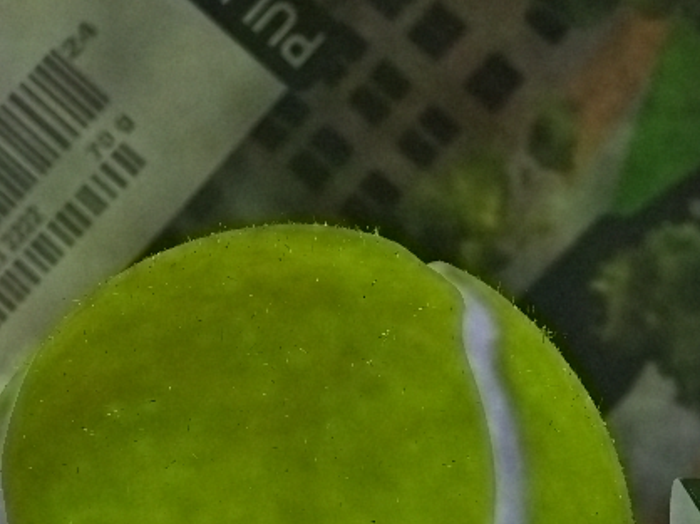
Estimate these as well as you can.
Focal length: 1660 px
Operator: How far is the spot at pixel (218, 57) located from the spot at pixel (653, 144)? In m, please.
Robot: 0.054m
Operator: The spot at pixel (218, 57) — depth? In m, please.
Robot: 0.200m
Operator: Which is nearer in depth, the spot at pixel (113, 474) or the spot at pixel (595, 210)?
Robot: the spot at pixel (113, 474)
